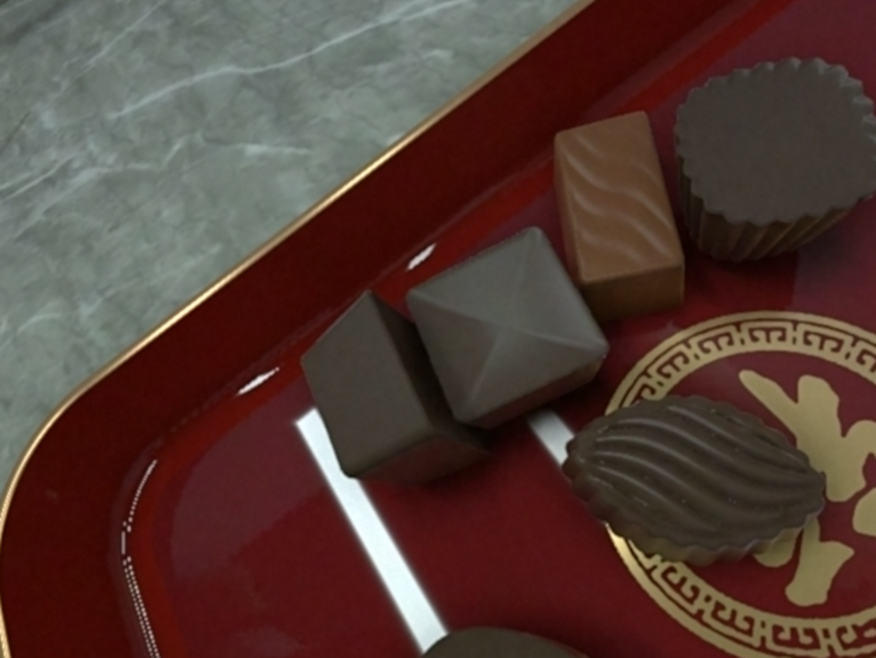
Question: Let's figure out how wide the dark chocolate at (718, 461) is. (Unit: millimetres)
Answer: 33

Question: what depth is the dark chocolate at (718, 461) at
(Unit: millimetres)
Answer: 68

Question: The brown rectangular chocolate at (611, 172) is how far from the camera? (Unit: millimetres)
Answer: 87

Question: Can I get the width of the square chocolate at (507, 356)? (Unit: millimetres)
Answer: 26

